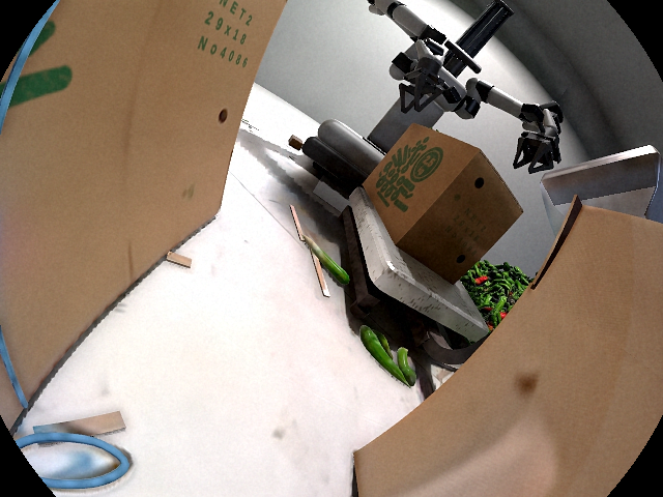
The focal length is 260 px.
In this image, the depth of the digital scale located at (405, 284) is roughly 33.5 cm.
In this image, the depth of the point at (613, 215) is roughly 9.7 cm.
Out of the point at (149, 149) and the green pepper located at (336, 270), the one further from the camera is the green pepper located at (336, 270).
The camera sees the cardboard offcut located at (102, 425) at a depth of 8.6 cm.
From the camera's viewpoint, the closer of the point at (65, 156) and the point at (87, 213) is the point at (65, 156).
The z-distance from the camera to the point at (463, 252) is 43.1 cm.
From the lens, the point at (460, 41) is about 74.0 cm away.
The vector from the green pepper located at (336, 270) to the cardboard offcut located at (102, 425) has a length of 36.2 cm.
